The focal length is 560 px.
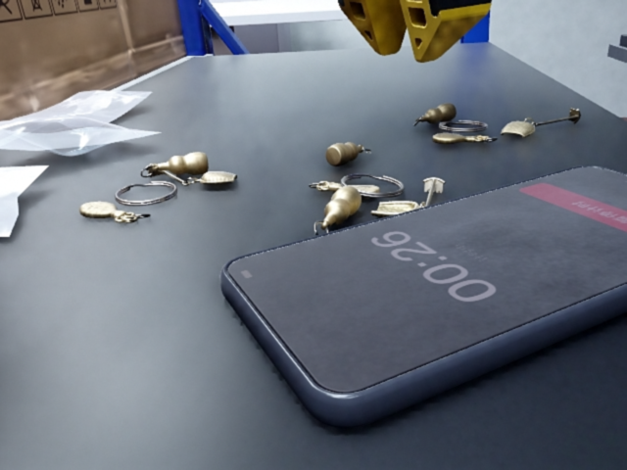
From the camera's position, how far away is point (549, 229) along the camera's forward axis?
0.182 m

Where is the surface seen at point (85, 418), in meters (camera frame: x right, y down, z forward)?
(-0.052, 0.042, 0.128)

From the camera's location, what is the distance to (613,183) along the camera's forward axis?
0.709ft

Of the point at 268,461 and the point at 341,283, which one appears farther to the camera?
the point at 341,283

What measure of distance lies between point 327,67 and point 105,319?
0.489 metres

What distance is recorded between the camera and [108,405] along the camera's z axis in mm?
132

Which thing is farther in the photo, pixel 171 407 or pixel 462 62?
pixel 462 62

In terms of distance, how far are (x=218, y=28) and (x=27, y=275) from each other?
63.3 centimetres

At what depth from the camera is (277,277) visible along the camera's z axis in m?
0.163

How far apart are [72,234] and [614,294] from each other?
0.193m

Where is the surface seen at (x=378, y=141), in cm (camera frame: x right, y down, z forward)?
(3.8, -5.4, 32.5)

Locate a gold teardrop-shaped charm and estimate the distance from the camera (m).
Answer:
(100,210), 0.238 m

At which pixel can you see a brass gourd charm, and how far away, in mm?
(338,150), 278 mm

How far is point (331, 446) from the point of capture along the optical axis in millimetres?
116

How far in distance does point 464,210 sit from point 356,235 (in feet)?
0.143

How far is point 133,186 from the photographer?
26.8cm

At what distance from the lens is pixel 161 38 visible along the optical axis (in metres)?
0.679

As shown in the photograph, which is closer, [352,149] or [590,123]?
[352,149]

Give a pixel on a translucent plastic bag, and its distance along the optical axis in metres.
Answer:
(82, 131), 0.304 metres

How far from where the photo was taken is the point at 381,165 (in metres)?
0.284

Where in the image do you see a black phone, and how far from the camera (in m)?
[405, 288], 0.153 m
